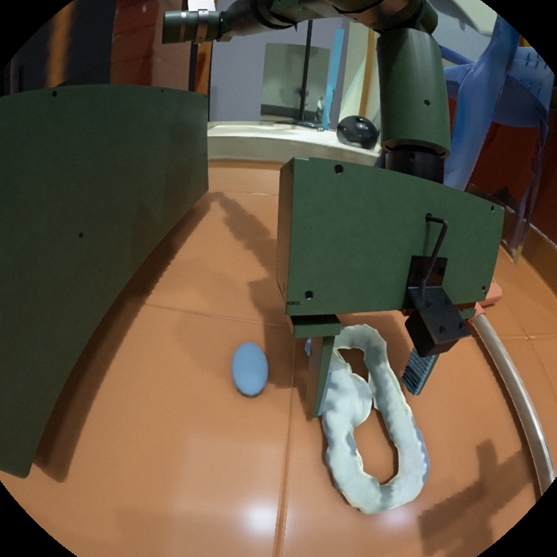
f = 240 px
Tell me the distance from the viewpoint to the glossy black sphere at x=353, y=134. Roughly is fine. 79 cm
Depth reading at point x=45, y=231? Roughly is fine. 10 cm
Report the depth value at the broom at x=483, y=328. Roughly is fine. 23 cm
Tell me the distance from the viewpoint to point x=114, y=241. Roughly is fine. 18 cm
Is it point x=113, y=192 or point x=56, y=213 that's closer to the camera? Point x=56, y=213
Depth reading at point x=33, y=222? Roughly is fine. 9 cm
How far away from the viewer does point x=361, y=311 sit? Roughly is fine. 11 cm
